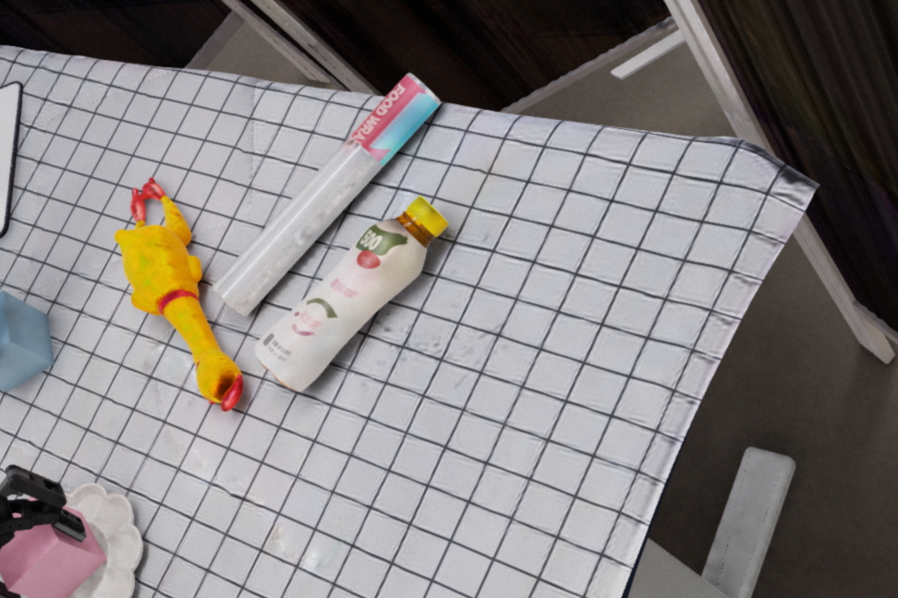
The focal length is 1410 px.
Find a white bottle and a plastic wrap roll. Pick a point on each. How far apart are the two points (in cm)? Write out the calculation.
White bottle: at (346, 301), depth ≈ 134.0 cm
Plastic wrap roll: at (295, 225), depth ≈ 142.4 cm
Difference in the image plane ≈ 10.2 cm
Depth difference = 142.4 - 134.0 = 8.4 cm
Straight-line distance = sqrt(difference in the image plane^2 + depth difference^2) = sqrt(10.2^2 + 8.4^2) = 13.2 cm
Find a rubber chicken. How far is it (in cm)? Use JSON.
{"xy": [175, 295], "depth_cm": 145.8}
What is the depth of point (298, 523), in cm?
133.6
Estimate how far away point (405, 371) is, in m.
1.347
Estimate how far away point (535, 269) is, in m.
1.325
